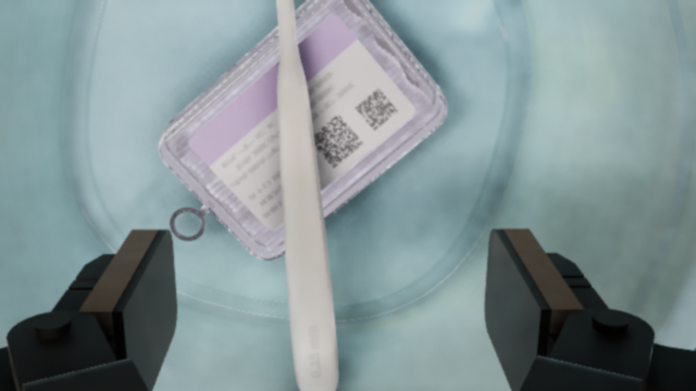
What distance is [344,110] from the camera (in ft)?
0.853

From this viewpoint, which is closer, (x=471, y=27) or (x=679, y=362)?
(x=679, y=362)

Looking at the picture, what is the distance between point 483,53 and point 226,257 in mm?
121

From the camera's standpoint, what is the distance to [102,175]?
0.950 ft

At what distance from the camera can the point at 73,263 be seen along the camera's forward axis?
0.283m

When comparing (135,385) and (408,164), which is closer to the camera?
(135,385)

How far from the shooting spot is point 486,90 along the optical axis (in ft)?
0.936

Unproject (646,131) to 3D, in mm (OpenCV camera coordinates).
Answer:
(90, -19, 240)

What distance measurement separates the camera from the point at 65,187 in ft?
0.942

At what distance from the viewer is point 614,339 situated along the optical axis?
0.109 m

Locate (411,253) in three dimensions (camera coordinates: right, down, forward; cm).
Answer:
(2.4, 2.2, 30.3)

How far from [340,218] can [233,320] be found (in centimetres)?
5.8

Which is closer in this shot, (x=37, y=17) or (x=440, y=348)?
(x=37, y=17)

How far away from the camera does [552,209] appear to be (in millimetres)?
276

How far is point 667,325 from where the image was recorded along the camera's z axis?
0.231m

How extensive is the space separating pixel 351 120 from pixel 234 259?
7.7cm

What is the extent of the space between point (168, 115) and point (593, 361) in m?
0.210
